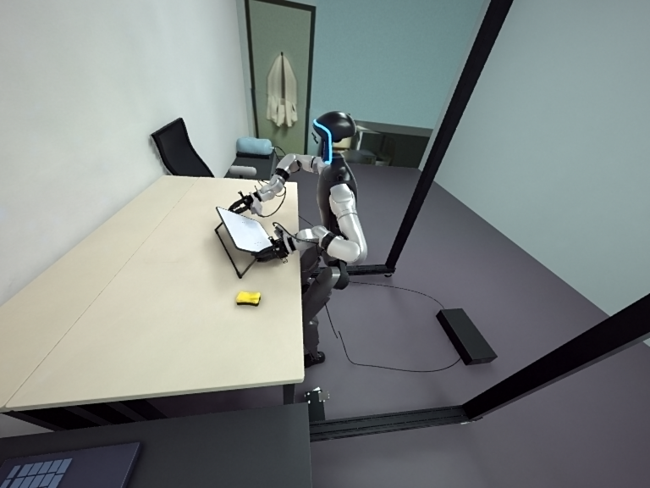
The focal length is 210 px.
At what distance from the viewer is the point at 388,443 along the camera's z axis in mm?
1023

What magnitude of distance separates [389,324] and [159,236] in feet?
4.785

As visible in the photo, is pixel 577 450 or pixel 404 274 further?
pixel 404 274

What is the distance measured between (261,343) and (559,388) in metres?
1.910

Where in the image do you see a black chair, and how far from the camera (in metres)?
(181, 148), 1.460 metres

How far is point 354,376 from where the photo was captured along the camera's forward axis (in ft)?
4.055

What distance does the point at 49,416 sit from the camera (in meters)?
0.626

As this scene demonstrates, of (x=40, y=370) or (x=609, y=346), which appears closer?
(x=40, y=370)

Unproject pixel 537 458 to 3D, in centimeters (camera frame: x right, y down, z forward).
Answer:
(105.1, 105.9, 104.3)

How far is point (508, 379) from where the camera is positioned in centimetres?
84.2

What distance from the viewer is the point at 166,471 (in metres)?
0.453

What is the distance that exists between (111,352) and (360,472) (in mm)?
1095

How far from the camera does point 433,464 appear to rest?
3.226ft

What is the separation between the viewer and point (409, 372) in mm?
1290

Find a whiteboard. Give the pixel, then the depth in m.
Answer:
[251, 241], 0.767 m

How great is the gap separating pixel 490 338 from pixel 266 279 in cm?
171.8

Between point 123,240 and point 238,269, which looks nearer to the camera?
point 238,269

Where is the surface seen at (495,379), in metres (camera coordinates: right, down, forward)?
(1.064, 0.842, 1.318)

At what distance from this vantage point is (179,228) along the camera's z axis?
0.894 metres
